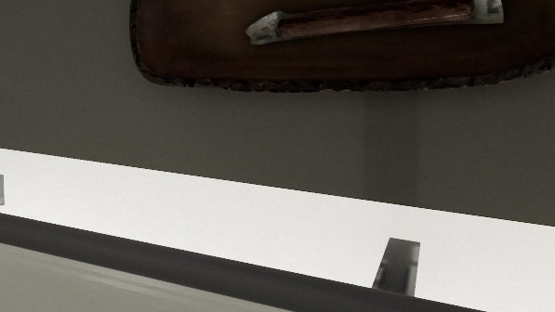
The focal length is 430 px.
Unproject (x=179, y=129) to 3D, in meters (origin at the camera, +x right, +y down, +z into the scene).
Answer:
(-0.126, -0.034, 0.554)

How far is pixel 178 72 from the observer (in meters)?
0.499

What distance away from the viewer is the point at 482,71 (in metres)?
0.377

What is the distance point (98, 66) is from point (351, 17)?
35.8 cm

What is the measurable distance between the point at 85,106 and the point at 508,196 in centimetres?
54.6

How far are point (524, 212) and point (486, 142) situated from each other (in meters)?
0.080

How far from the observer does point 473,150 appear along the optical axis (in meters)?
0.434

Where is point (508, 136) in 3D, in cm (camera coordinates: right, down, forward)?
(23.2, -2.0, 42.2)

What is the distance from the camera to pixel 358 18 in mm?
426

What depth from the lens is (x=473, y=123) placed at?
17.00 inches

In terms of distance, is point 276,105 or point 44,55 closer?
point 276,105

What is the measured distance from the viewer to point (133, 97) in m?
0.574

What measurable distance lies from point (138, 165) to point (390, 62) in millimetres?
357

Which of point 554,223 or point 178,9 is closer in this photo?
point 554,223

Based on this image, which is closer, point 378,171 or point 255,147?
point 378,171

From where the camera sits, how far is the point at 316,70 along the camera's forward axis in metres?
0.454

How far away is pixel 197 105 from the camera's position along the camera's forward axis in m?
0.541
